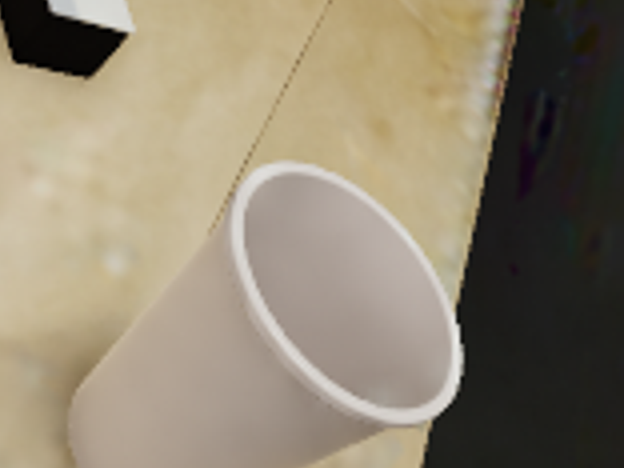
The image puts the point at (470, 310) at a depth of 1254 mm.
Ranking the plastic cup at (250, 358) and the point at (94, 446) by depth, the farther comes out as the point at (94, 446).
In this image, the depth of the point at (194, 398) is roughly 406 mm.
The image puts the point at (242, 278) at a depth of 378 mm.
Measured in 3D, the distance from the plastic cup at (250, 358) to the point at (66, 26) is 236 mm.
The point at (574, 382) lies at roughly 1199 mm from the camera.
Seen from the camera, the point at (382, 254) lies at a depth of 458 mm.
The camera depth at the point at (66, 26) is 554 mm.
